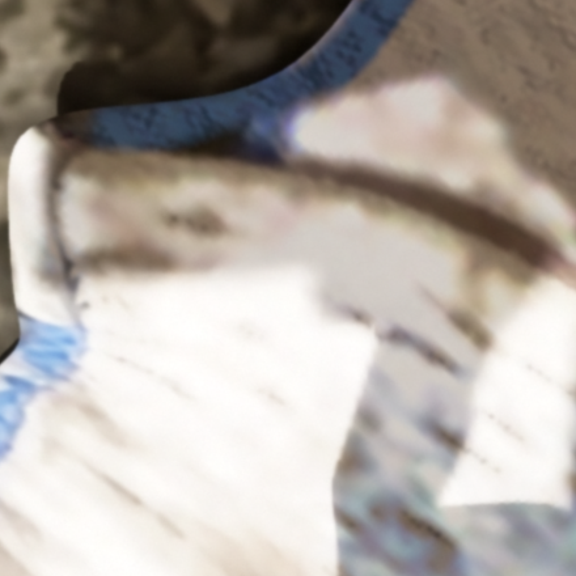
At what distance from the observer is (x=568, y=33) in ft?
0.635

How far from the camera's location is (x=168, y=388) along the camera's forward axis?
206 mm

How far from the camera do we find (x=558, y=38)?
7.63 inches

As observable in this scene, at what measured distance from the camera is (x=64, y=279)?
19.7 centimetres

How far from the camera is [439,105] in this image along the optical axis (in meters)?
0.195

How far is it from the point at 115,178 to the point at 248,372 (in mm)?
31

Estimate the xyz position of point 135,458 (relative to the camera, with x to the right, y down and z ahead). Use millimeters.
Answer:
(-21, 24, 210)

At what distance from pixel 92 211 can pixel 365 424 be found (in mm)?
46

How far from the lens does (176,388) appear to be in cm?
20.5

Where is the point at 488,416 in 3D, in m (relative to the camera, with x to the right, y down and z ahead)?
(0.027, 0.017, 0.202)

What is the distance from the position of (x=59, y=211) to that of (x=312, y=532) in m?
0.056

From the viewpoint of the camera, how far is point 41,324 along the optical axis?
7.92 inches

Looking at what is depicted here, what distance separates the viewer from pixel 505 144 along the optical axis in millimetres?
196

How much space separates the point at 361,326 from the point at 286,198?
0.020 meters

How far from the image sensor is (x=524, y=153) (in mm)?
196

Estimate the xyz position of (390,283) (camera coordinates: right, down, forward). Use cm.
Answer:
(1.3, -0.1, 19.7)
